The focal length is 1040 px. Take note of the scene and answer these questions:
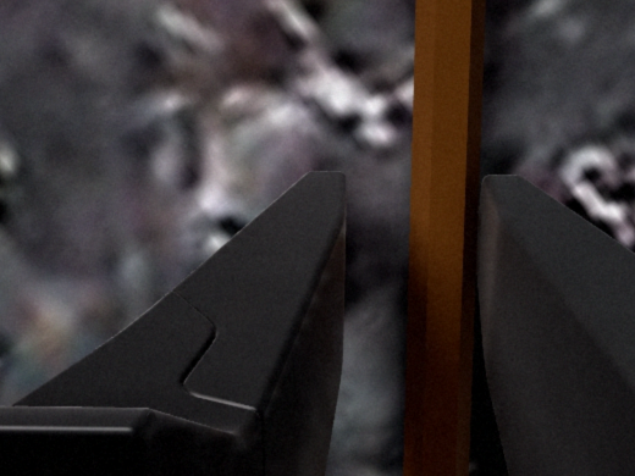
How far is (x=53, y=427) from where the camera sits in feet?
0.13

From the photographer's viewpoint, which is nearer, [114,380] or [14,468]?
[14,468]

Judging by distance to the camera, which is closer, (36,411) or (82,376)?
(36,411)

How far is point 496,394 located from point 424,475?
0.02 meters

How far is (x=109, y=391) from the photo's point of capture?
6.5 cm

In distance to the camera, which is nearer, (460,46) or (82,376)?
(82,376)

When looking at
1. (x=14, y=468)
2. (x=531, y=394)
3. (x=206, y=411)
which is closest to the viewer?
(x=14, y=468)

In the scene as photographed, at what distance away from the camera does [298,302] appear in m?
0.08

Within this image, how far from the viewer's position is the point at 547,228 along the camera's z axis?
9.3 cm

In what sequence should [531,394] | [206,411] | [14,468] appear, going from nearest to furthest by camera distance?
[14,468] < [206,411] < [531,394]

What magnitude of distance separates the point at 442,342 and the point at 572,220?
2.3 centimetres

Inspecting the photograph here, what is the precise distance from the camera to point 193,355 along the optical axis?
0.228 feet

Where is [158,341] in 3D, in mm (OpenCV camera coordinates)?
(-11, 7, 72)

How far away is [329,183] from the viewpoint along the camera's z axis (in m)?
0.10

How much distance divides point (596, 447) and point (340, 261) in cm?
3.1

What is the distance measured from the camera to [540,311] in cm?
8.5

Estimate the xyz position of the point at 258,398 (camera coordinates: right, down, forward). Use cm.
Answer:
(-0.4, 1.0, 6.4)

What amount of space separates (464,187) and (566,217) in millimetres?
16

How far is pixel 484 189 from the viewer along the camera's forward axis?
108 millimetres

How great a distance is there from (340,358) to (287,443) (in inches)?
1.13

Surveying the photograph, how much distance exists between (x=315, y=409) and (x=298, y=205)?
0.81 inches

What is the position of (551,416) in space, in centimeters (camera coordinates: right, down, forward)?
(1.9, 1.5, 8.4)

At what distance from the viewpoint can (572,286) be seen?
81 millimetres
